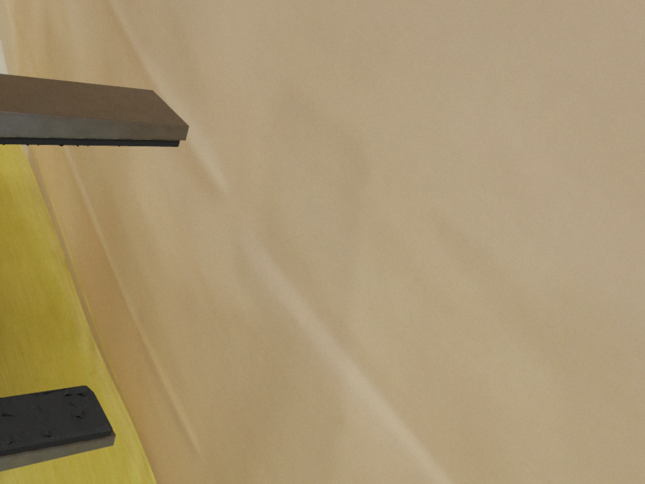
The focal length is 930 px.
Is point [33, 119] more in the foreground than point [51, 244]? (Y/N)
Y.
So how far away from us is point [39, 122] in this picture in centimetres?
21.6 cm.
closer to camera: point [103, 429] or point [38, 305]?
Point [103, 429].
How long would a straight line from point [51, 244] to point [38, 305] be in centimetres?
6.9 cm.
